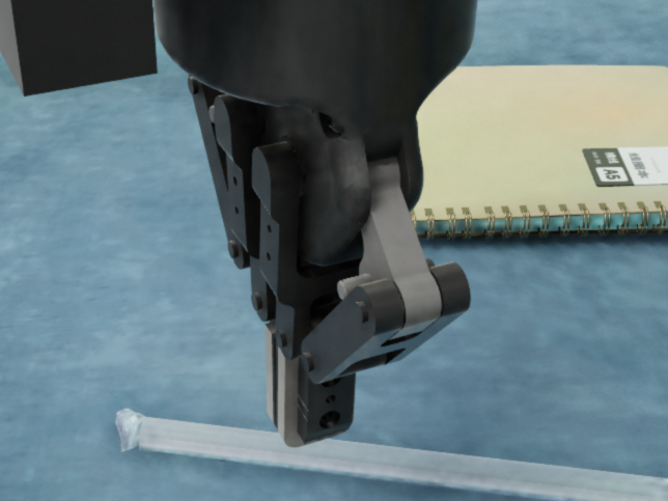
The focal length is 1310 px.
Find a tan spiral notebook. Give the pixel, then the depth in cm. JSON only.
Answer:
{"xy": [528, 168], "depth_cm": 62.4}

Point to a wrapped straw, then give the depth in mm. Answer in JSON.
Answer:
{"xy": [161, 440], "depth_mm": 472}

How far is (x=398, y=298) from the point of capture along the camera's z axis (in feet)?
0.952

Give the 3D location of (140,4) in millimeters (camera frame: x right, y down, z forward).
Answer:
(-35, -44, 242)

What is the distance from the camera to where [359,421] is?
494 millimetres

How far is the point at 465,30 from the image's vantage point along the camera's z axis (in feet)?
0.970

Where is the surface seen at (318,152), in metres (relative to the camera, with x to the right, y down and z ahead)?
(-0.003, -0.022, 0.300)

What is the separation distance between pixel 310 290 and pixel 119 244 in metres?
0.262

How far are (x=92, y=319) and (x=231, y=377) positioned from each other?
67mm

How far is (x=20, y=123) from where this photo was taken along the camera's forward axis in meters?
0.664

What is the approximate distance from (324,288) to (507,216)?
10.43 inches

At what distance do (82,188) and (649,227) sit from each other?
10.42 inches

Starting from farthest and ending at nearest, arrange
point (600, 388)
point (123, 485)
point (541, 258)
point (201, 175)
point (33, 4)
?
point (201, 175) > point (541, 258) > point (600, 388) > point (123, 485) > point (33, 4)

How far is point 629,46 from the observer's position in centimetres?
75.7

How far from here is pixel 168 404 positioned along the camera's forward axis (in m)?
0.500

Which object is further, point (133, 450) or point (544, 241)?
point (544, 241)

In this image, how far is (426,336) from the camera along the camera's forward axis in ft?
1.044

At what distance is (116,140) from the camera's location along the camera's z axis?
2.148 ft

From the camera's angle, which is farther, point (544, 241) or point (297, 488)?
point (544, 241)
